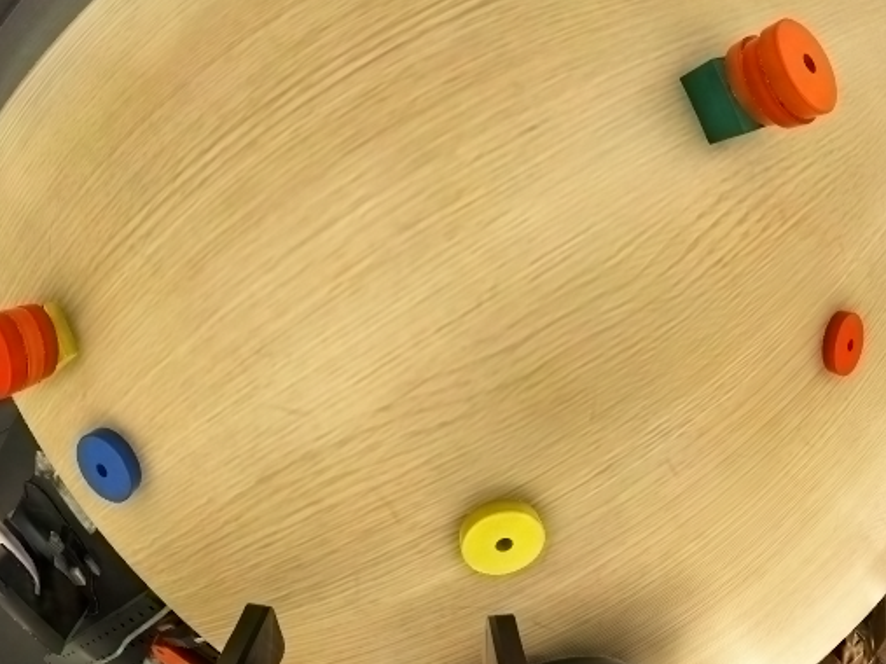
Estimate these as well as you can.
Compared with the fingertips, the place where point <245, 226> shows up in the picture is higher.
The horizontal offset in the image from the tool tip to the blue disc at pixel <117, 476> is 13 centimeters left.
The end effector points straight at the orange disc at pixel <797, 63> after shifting 13 centimeters right and 17 centimeters up.
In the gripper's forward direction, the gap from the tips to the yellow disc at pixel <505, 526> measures 5 centimeters.
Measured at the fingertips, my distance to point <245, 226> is 14 centimeters.
